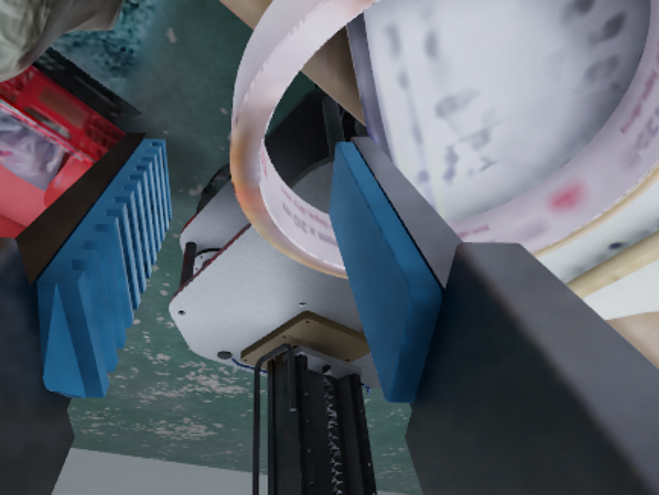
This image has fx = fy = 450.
Which is the closer of the two, pixel (560, 54) or the beige rod @ (589, 284)?
=> pixel (560, 54)
Looking at this photo, is pixel (550, 14) or pixel (119, 20) farther from where the picture was taken?
=> pixel (119, 20)
How far into the scene is pixel (152, 110), counting from the camera?
=> 85.9 cm
For this image, determine the depth of pixel (503, 290).
=> 3.6 cm
